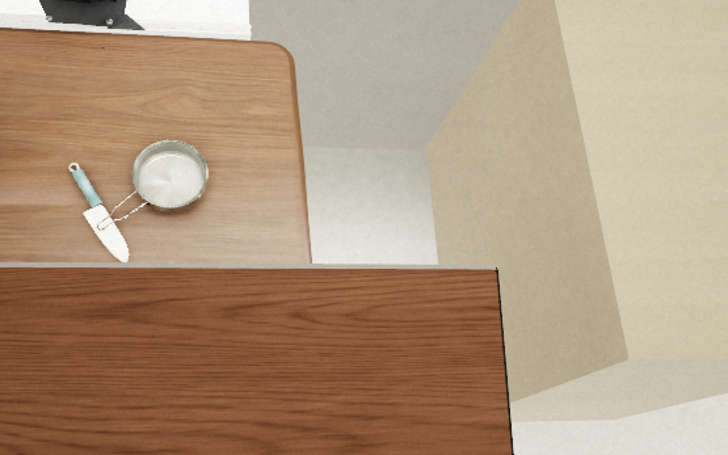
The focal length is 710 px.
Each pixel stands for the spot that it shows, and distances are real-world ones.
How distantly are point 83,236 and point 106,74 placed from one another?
0.787ft

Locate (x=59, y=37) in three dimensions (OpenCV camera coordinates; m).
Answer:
(-0.427, -0.266, 0.962)

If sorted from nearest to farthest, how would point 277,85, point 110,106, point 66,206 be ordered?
point 66,206
point 110,106
point 277,85

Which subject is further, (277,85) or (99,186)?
(277,85)

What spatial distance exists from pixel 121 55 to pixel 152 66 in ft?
0.15

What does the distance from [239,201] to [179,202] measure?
79 mm

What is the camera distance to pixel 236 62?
100.9 centimetres

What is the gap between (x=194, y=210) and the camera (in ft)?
3.01

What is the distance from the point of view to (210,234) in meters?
0.91

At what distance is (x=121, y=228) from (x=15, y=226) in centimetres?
12.8

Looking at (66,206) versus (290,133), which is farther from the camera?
(290,133)

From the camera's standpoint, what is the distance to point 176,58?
99.0 centimetres

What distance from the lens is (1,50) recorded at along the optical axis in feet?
3.07

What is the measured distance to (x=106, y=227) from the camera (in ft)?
2.88

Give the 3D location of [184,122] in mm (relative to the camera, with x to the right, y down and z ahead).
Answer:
(-247, -144, 957)

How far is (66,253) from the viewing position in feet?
2.82

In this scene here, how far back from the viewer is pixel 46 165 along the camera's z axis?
2.931ft
